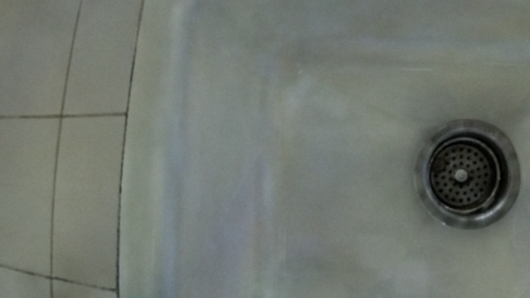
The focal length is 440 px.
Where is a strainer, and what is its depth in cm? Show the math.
Location: (465, 178)
Opposite edges: (460, 144), (460, 203)
Span in pixels = 203 − 144 = 59 px
Real span ≈ 6.7 cm
Depth = focal length × real span / span in pixels = 440 × 6.7 / 59 = 50.0 cm
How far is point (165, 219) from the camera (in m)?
0.254
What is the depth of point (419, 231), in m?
0.426
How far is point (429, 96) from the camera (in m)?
0.438
